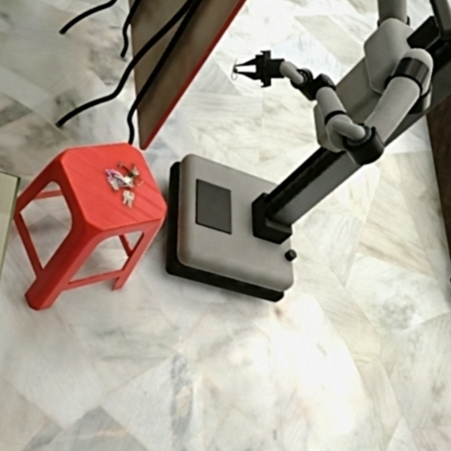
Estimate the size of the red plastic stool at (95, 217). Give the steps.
Physical size ~ 46.8 cm
Edges: (20, 238), (163, 199)
Size in the image = sqrt((163 - 20)**2 + (238 - 199)**2) = 148 px
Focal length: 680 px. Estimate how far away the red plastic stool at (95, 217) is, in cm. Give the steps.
Distance from the camera = focal length * physical size / size in the image = 680 * 46.8 / 148 = 215.0 cm
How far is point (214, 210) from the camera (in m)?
2.479
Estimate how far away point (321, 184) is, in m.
2.318
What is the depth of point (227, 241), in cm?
244.5
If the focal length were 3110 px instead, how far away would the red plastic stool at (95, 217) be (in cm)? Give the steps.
Distance from the camera = focal length * physical size / size in the image = 3110 * 46.8 / 148 = 983.4 cm
